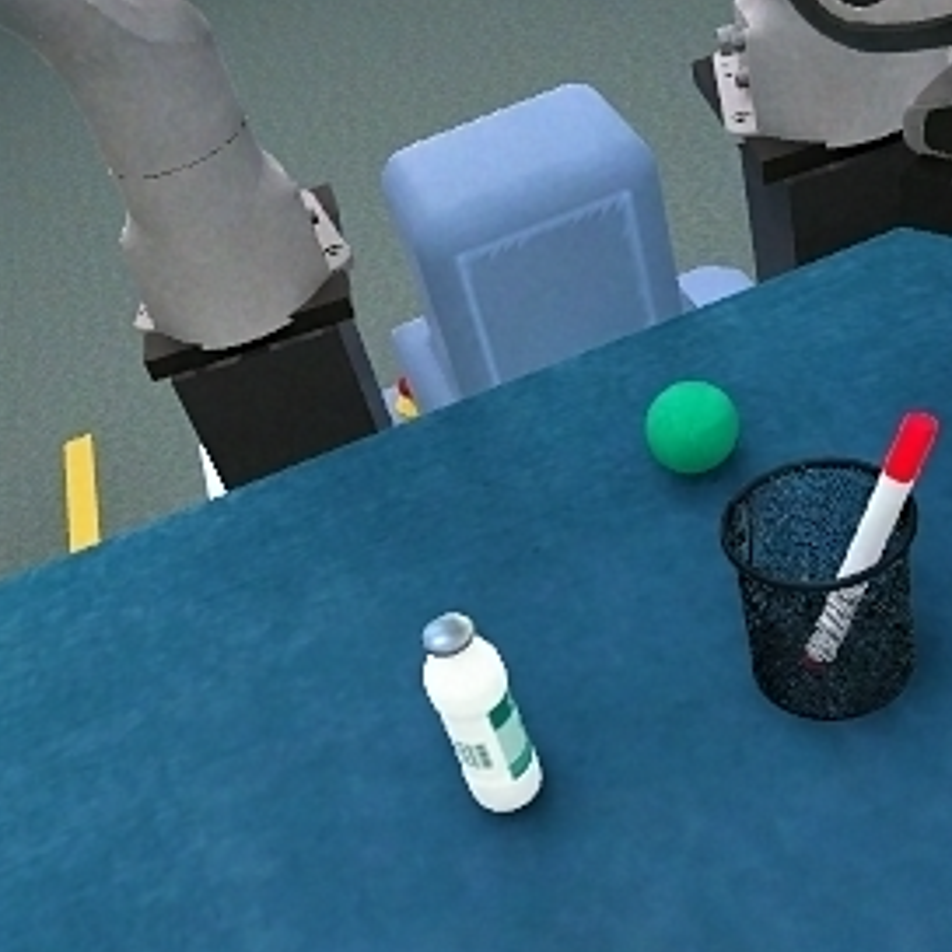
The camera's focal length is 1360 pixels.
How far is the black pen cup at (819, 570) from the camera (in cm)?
66.7
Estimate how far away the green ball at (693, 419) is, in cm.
80.1
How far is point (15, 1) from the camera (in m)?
0.870
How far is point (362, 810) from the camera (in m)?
0.716
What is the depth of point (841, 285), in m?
0.921
